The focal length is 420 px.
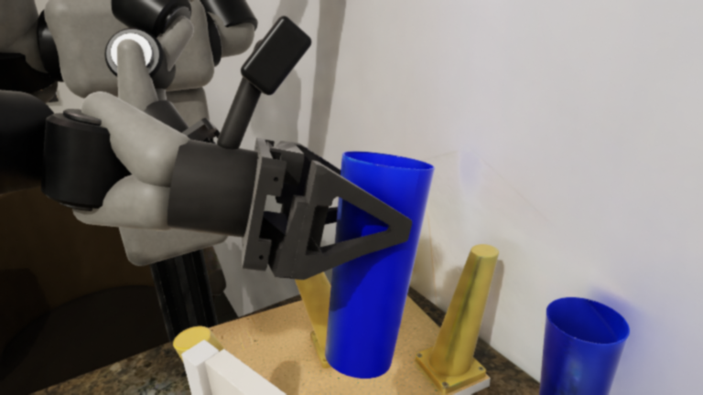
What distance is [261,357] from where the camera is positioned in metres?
0.54

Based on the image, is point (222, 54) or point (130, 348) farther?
point (130, 348)

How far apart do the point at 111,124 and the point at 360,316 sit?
19.8 centimetres

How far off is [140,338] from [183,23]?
1.13 metres

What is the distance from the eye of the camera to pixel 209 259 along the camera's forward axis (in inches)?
49.32

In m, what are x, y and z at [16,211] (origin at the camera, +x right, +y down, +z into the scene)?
(-1.062, 0.045, 1.342)

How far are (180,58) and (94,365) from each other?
1010mm

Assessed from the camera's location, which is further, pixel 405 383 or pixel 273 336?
pixel 273 336

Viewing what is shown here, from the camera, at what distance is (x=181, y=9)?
1.495 feet

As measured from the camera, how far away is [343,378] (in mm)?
500

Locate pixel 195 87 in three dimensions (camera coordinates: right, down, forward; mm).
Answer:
(-237, -168, 643)

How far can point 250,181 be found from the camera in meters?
0.25

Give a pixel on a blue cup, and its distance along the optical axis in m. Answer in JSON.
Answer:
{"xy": [587, 358], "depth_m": 0.347}

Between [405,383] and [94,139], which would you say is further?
[405,383]

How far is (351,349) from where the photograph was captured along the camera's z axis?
298mm

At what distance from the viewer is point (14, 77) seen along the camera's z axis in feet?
1.82

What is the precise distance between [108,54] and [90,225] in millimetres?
1256

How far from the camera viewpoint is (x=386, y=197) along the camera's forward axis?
0.27 m
